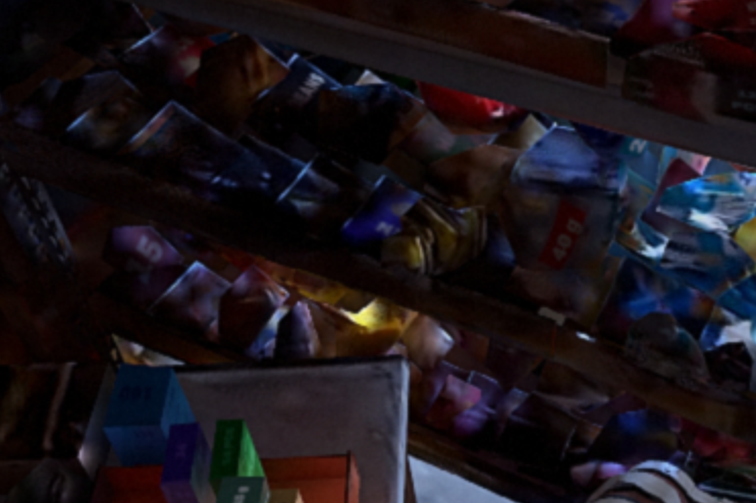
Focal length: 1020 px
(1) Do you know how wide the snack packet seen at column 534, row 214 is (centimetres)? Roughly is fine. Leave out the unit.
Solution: 13
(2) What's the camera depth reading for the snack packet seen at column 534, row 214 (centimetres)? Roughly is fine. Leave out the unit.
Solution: 106
